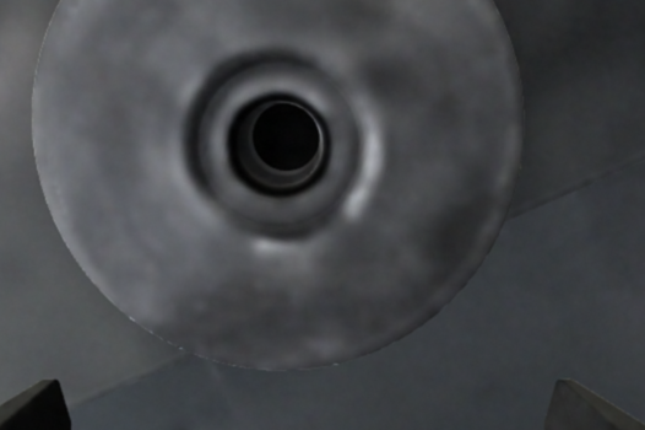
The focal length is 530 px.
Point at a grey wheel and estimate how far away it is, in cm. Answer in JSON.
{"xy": [131, 191], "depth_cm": 10.8}
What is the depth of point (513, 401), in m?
0.783
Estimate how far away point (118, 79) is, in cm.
10.3
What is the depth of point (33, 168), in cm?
14.7
